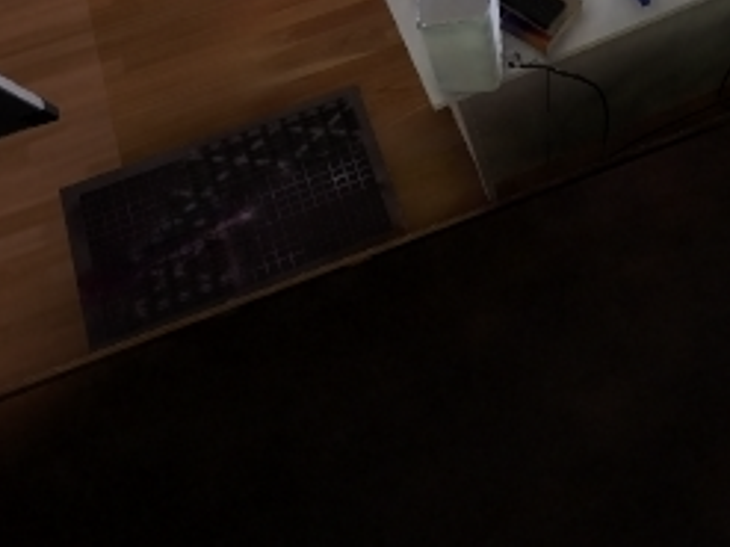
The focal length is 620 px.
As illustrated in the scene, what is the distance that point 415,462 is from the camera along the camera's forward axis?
1.515 meters

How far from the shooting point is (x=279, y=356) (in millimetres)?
1651

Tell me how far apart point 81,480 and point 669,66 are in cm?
157.6

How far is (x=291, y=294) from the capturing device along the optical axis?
5.483ft

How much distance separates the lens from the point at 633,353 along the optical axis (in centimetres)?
140.4

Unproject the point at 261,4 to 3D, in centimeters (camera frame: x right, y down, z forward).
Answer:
(-26.7, -76.7, 185.5)

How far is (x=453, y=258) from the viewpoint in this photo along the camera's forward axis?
1.570m

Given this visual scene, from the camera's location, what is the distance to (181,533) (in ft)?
5.377

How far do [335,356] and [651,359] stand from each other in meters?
0.750

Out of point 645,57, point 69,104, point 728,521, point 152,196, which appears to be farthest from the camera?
point 69,104

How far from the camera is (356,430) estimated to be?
156.7 centimetres

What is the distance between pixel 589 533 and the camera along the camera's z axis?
137.7 cm

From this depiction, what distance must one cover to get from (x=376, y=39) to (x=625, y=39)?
89.9cm

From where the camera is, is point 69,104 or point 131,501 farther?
point 69,104

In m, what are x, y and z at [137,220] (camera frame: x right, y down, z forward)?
(-0.519, -0.153, 1.819)

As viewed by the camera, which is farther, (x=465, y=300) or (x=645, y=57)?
(x=465, y=300)

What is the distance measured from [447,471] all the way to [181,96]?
1.196 metres
